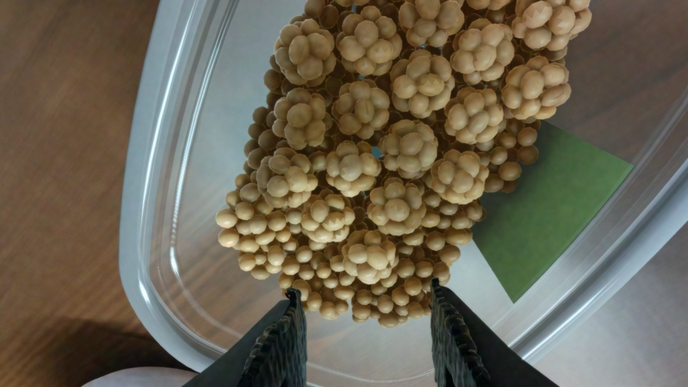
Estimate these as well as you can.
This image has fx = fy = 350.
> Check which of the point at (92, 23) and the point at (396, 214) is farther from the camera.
The point at (92, 23)
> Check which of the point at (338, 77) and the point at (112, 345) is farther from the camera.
The point at (112, 345)
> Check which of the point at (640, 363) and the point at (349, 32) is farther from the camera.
The point at (640, 363)
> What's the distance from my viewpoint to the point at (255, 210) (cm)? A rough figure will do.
12 centimeters
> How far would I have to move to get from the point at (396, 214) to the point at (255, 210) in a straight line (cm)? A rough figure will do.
5 centimeters
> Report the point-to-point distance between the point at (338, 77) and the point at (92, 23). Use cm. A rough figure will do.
10 centimeters
